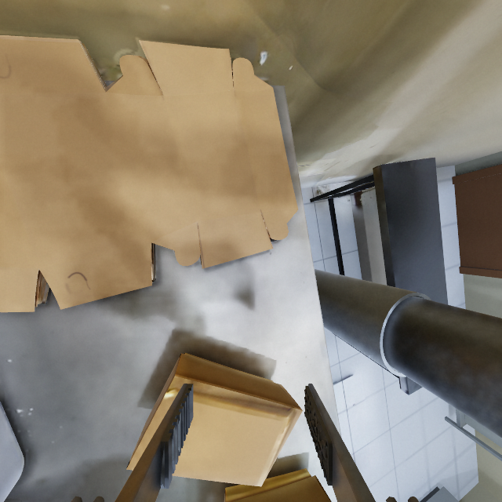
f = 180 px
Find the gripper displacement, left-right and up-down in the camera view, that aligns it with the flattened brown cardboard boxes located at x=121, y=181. left: 12.2cm / up: 17.3cm
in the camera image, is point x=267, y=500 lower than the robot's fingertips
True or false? true
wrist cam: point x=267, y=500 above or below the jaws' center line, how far down: 20.4cm
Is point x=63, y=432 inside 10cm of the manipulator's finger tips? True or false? false
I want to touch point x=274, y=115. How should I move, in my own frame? right: 3.1cm / up: 26.8cm / forward: 8.8cm
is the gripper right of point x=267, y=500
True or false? false
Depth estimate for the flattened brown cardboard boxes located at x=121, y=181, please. approximately 17.1cm
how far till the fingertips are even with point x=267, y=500 approximately 9.1cm
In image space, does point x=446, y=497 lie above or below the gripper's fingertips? below
